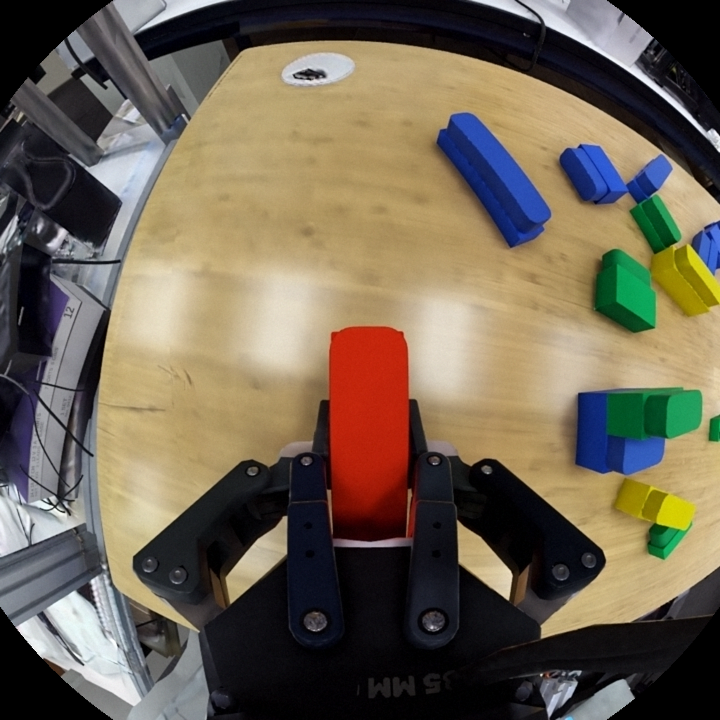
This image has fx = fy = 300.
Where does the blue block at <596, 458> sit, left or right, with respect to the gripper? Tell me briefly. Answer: Right!
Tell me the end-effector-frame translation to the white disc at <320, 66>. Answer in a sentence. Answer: In the end effector's own frame, reaching the white disc at <320, 66> takes a move of 0.052 meters left, 0.316 meters up and 0.248 meters forward.
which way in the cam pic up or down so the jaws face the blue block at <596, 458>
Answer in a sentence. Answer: Shift down, then it points at the blue block at <596, 458>.
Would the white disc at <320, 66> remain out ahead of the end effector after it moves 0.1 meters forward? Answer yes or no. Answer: Yes
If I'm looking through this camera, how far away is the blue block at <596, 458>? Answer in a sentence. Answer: I'd say 0.176 meters.
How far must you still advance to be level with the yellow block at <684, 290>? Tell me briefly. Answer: Around 0.084 meters forward.
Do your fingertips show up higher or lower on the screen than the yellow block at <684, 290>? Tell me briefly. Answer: In the photo, the fingertips appear lower than the yellow block at <684, 290>.
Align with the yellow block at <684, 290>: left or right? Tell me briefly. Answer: Right, I think.
